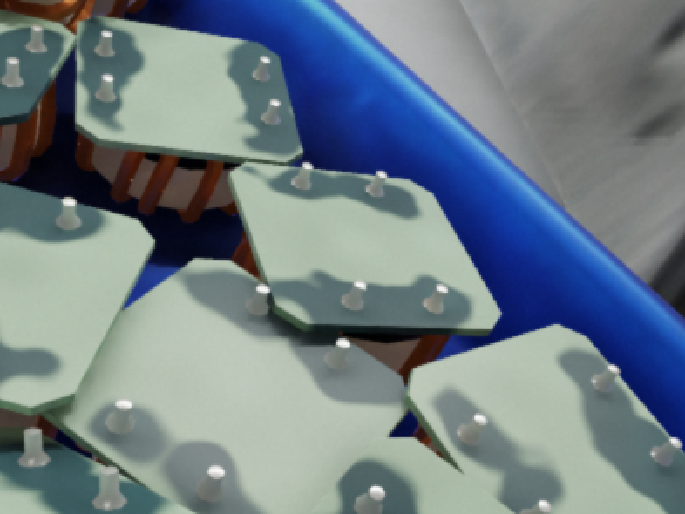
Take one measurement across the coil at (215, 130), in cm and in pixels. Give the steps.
Actual size: about 3.6 cm
Endpoints: (75, 107), (301, 145)
Size in pixels = sqrt((301 - 75)^2 + (145 - 107)^2) = 229 px
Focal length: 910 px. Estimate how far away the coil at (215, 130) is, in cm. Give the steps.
Depth = focal length * actual size / size in pixels = 910 * 3.6 / 229 = 14.3 cm
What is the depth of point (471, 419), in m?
0.12
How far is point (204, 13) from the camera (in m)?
0.19
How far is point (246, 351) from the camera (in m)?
0.12
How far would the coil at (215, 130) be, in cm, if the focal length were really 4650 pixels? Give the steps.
Depth = focal length * actual size / size in pixels = 4650 * 3.6 / 229 = 73.1 cm
